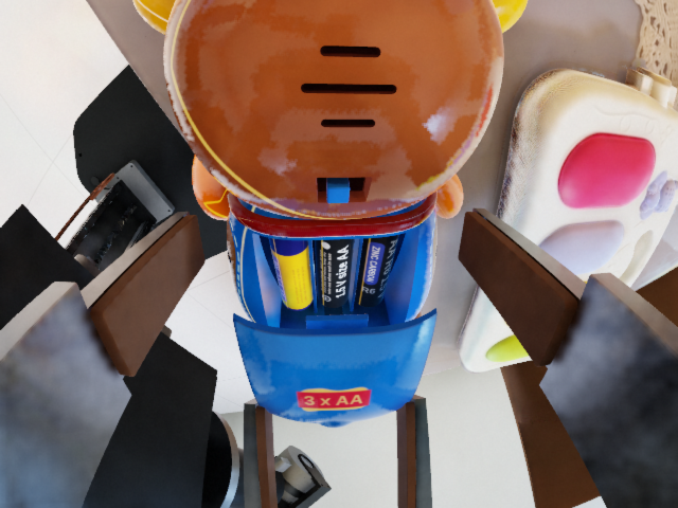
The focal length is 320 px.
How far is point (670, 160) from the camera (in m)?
0.114
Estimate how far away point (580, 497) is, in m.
0.280
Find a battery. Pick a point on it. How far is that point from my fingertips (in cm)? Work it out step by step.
Where the fingertips would meet: pixel (332, 236), depth ≈ 8.5 cm
Battery: pixel (337, 282), depth ≈ 12.0 cm
Ahead = object depth - fingertip depth = 12.0 - 8.5 = 3.5 cm
Right of the fingertips ≈ 0.1 cm
Down from the fingertips ≈ 1.6 cm
Distance = sqrt(ahead^2 + right^2 + down^2) = sqrt(3.5^2 + 0.1^2 + 1.6^2) = 3.8 cm
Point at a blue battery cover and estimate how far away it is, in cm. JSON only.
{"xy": [334, 388], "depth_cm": 7.9}
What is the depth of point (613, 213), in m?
0.143
